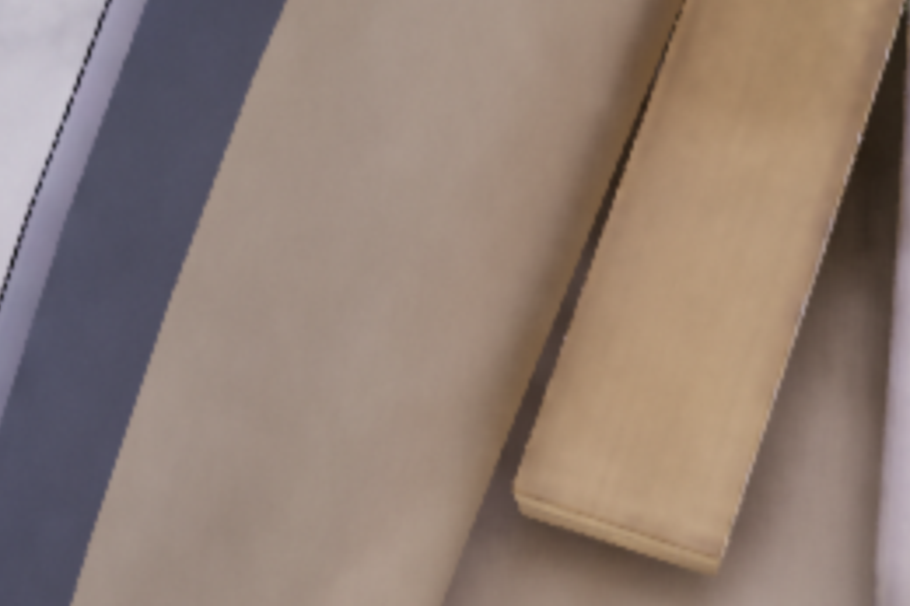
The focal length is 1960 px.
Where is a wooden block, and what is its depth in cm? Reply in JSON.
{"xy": [645, 317], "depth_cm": 23.1}
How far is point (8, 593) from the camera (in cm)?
13.3
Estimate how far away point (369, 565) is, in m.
0.207
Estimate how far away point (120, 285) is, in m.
0.140
